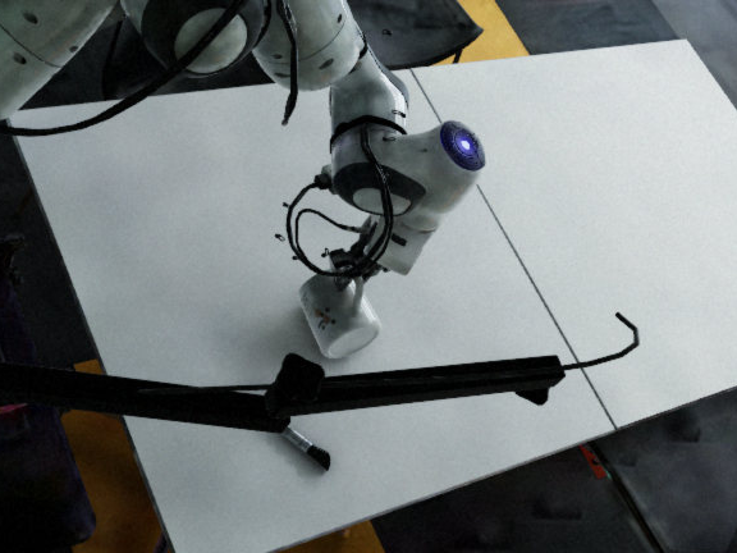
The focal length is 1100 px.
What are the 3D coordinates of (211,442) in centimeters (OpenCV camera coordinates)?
(-21.2, 22.4, 148.5)

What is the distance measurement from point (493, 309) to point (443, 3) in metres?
1.085

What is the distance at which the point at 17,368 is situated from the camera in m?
0.694

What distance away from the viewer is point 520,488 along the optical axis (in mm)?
2545

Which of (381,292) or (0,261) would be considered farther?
(381,292)

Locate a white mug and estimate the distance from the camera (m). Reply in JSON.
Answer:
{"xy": [342, 333], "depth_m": 1.565}

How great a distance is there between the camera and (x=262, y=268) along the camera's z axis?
5.494 ft

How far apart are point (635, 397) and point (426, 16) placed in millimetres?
1170

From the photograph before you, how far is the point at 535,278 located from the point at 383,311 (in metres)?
0.314

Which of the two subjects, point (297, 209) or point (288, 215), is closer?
point (288, 215)

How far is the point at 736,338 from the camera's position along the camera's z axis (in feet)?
6.575

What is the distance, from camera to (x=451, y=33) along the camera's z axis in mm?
2599

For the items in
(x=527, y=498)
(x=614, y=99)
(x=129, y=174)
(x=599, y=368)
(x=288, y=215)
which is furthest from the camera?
(x=527, y=498)

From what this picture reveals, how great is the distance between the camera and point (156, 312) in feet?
5.113

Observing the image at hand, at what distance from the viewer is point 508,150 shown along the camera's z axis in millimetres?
2037

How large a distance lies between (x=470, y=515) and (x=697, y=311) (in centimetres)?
74.4

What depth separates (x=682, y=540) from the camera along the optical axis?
2.094m

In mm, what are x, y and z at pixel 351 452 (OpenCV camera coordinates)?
(-25, 249, 1563)
